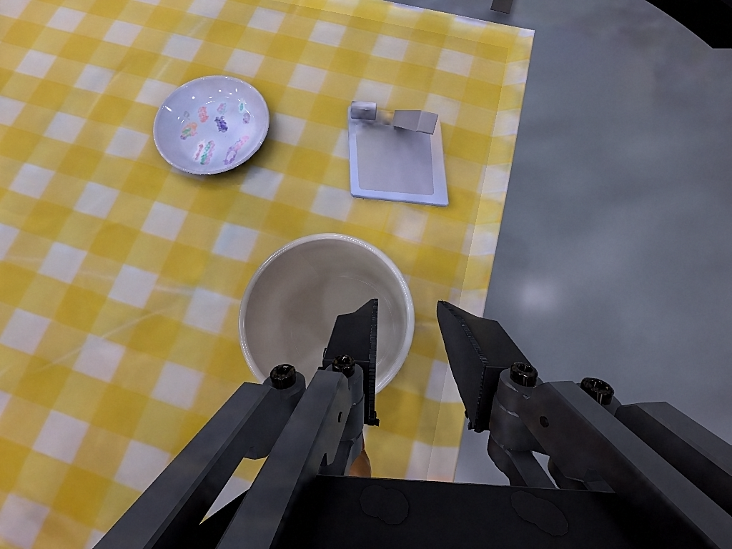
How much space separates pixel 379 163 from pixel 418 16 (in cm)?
16.8

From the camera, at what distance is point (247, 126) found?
24.5cm

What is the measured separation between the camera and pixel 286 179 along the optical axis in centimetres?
23.6

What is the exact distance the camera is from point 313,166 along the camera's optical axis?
0.239 m

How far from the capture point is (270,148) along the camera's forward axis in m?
0.243

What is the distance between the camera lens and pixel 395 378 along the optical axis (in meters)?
0.201

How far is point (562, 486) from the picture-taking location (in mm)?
63

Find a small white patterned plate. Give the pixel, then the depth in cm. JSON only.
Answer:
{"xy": [187, 139], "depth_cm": 24.2}

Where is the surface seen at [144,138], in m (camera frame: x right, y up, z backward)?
(-0.189, 0.116, -0.244)

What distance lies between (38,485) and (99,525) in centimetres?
5.0

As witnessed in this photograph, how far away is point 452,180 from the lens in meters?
0.235

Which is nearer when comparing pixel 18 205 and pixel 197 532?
pixel 197 532

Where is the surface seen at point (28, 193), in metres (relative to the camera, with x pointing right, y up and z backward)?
(-0.276, 0.067, -0.235)

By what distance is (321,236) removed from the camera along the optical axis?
13.2cm

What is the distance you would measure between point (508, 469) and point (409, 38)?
1.099 ft

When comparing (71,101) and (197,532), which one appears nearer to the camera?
(197,532)

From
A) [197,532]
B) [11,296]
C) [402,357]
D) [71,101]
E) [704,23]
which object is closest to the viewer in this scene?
[704,23]

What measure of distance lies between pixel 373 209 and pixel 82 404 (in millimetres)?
249

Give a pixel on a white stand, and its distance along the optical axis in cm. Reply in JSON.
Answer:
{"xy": [412, 163], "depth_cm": 23.4}
